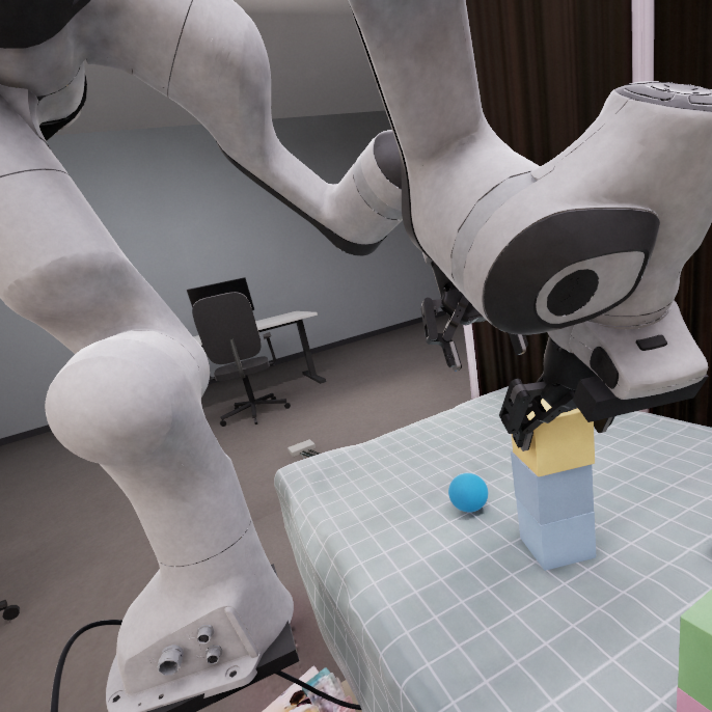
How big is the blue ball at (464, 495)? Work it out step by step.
Actual span ≈ 6.2 cm
Endpoints: (454, 506), (482, 478)
Apparent span = √((482 - 454)² + (506 - 478)²) = 40 px
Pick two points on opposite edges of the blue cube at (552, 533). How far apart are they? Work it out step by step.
Actual span ≈ 9.9 cm
Endpoints: (520, 535), (594, 531)
Apparent span = √((594 - 520)² + (535 - 531)²) = 74 px
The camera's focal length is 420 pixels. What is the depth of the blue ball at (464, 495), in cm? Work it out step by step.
Depth = focal length × actual span / apparent span = 420 × 6.2 / 40 = 65.1 cm
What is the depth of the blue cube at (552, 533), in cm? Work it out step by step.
Depth = focal length × actual span / apparent span = 420 × 9.9 / 74 = 56.2 cm
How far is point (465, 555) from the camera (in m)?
0.597
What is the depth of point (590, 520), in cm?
52.6
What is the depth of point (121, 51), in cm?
39.4
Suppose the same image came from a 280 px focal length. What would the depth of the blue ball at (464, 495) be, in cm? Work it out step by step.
Depth = focal length × actual span / apparent span = 280 × 6.2 / 40 = 43.4 cm
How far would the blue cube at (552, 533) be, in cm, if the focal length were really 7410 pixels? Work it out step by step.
Depth = focal length × actual span / apparent span = 7410 × 9.9 / 74 = 991.3 cm
